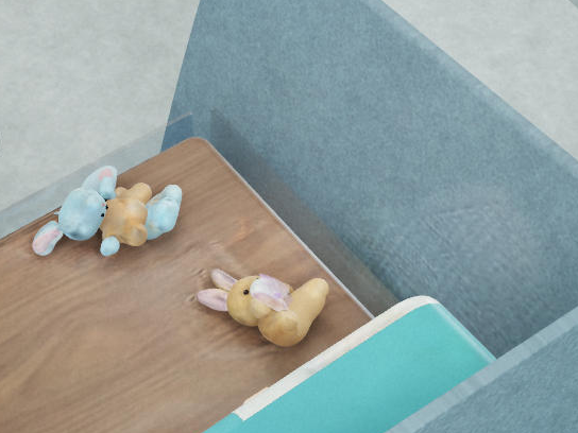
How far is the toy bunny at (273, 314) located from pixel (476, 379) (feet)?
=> 1.1 feet
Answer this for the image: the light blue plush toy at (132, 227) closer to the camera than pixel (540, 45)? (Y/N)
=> Y
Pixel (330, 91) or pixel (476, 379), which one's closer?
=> pixel (476, 379)
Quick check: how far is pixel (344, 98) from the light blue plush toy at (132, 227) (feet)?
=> 0.6 feet
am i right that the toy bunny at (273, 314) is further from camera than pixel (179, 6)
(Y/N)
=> N
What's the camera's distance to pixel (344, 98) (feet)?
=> 4.2 feet
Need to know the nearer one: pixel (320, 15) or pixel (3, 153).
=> pixel (320, 15)
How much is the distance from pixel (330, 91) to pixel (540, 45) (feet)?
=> 3.6 feet
